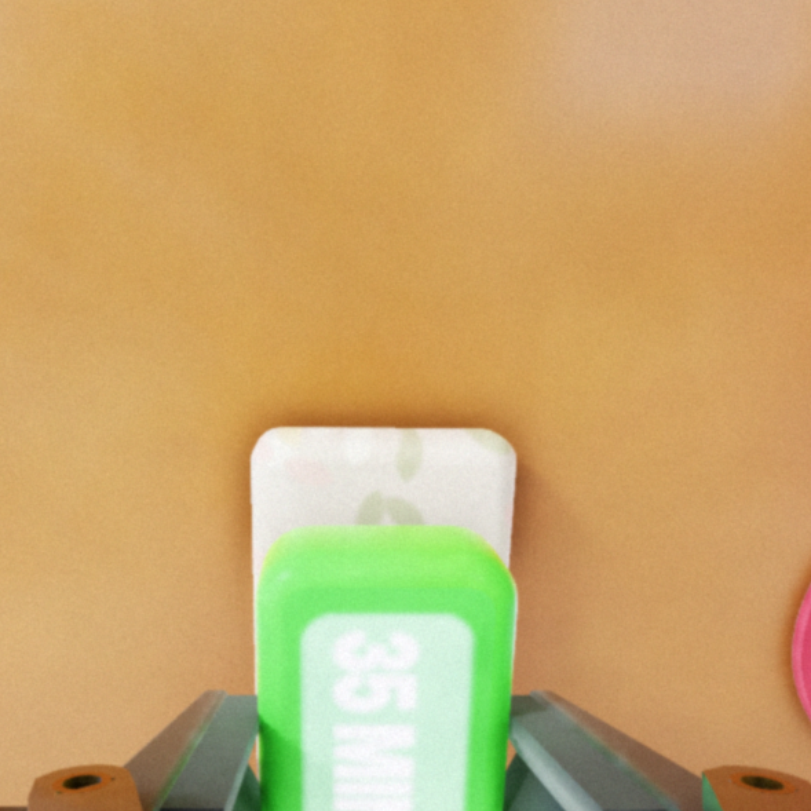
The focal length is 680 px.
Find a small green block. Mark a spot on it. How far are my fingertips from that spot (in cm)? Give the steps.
Where the fingertips would meet: at (378, 748), depth ~ 13.3 cm
Small green block: at (358, 803), depth ~ 11.9 cm
Forward = object depth - fingertip depth = 11.9 - 13.3 = -1.4 cm
Right of the fingertips ~ -0.5 cm
Down from the fingertips ~ 0.4 cm
Total distance = sqrt(forward**2 + right**2 + down**2) = sqrt((-1.4)**2 + (-0.5)**2 + 0.4**2) = 1.5 cm
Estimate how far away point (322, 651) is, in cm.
11.2
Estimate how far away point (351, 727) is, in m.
0.115
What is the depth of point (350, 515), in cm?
15.3
